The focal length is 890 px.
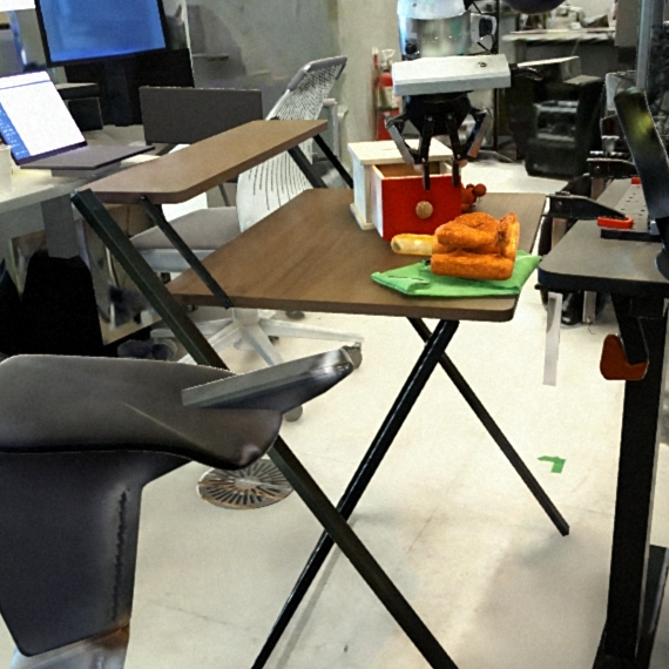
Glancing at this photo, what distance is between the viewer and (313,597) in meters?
1.654

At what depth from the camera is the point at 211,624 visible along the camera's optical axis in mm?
1596

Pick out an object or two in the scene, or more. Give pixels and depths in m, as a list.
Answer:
- green cloth [404, 278]: 1.082 m
- chunky orange toy [484, 243]: 1.059 m
- grey office chair [55, 490]: 0.600 m

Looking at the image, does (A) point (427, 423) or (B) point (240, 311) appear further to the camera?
(B) point (240, 311)

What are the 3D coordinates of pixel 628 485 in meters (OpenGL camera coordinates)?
(0.423, -0.217, -1.255)

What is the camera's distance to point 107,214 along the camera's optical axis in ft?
3.585

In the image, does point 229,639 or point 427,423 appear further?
point 427,423

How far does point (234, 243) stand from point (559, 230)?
0.492 meters

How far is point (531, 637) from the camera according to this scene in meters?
1.527

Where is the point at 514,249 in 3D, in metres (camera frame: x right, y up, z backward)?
(0.218, 0.103, -1.062)

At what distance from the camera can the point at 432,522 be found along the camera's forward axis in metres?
1.868

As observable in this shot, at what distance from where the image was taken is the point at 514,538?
180.4 cm

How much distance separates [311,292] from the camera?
109.4cm

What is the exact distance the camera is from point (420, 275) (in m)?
1.138

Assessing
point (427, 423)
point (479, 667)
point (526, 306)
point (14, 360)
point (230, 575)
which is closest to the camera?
point (14, 360)

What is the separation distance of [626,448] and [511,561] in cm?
57.4

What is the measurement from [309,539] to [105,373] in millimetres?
1260

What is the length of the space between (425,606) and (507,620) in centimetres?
15.1
